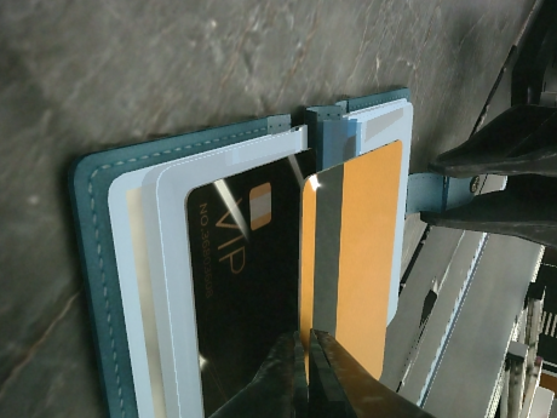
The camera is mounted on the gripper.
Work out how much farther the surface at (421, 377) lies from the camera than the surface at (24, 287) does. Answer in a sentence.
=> That's about 9.6 inches.
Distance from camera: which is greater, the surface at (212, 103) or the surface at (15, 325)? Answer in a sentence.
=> It's the surface at (212, 103).
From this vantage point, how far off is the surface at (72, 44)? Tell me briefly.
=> Roughly 3.4 inches from the viewpoint.
